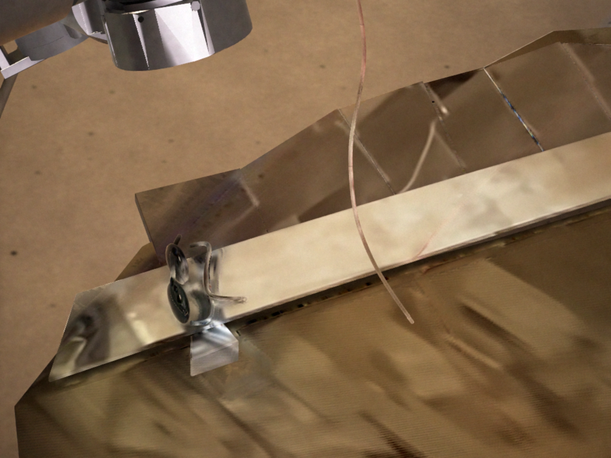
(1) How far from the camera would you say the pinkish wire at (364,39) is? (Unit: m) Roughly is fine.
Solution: 1.9 meters.
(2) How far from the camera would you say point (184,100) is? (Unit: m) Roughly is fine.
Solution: 2.9 meters.
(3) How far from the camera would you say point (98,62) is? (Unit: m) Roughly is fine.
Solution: 3.0 meters.
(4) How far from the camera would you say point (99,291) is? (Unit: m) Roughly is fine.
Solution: 2.0 meters.
